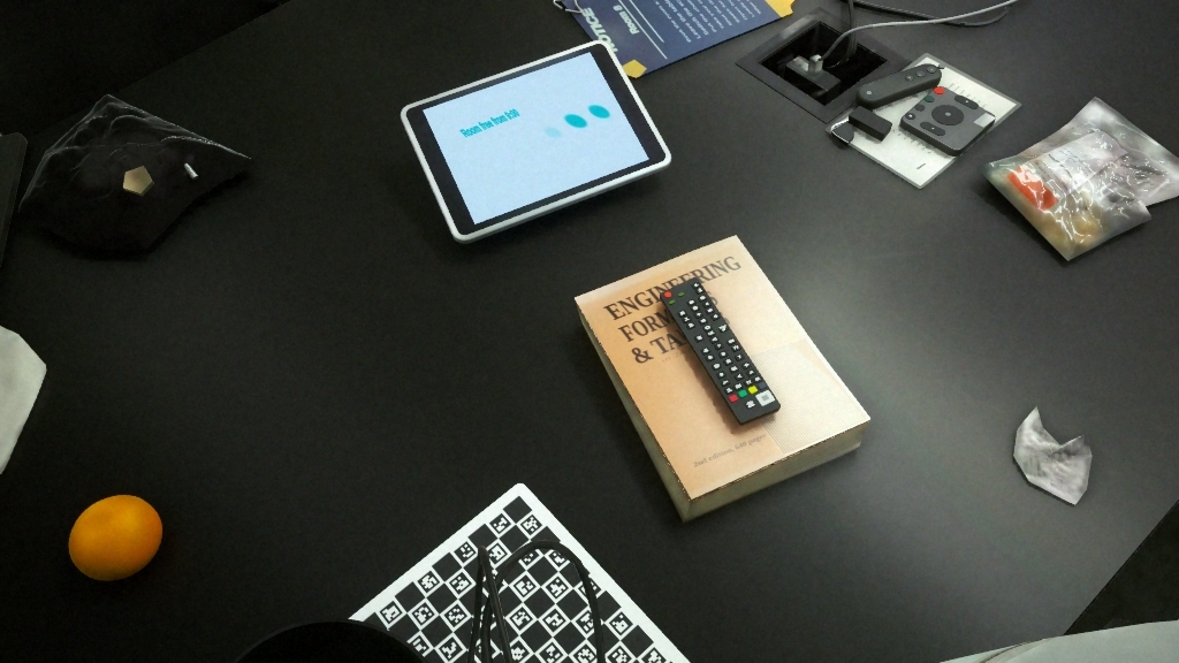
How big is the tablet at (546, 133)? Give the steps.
Physical size ≈ 26.3 cm
Edge pixels: (427, 178), (640, 98)
Apparent size = √((640 − 427)² + (178 − 98)²) = 228 px
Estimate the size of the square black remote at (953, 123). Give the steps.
Physical size ≈ 8.2 cm
Edge pixels: (917, 103), (978, 138)
Apparent size = √((978 − 917)² + (138 − 103)²) = 70 px
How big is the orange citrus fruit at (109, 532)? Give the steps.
Physical size ≈ 7.2 cm
Edge pixels: (86, 509), (143, 566)
Apparent size = √((143 − 86)² + (566 − 509)²) = 81 px
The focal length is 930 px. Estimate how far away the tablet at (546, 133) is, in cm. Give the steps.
Depth = focal length × physical size / apparent size = 930 × 26.3 / 228 = 107.3 cm
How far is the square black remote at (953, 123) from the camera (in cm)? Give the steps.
Depth = focal length × physical size / apparent size = 930 × 8.2 / 70 = 108.9 cm
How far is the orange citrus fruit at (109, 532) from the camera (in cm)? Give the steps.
Depth = focal length × physical size / apparent size = 930 × 7.2 / 81 = 82.7 cm
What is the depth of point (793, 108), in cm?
113.1
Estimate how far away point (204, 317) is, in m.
1.003
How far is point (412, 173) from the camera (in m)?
1.109
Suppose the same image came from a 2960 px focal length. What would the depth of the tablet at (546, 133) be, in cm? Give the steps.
Depth = focal length × physical size / apparent size = 2960 × 26.3 / 228 = 341.4 cm
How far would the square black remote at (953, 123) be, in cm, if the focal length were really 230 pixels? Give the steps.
Depth = focal length × physical size / apparent size = 230 × 8.2 / 70 = 26.9 cm
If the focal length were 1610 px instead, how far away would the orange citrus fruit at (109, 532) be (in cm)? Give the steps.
Depth = focal length × physical size / apparent size = 1610 × 7.2 / 81 = 143.1 cm
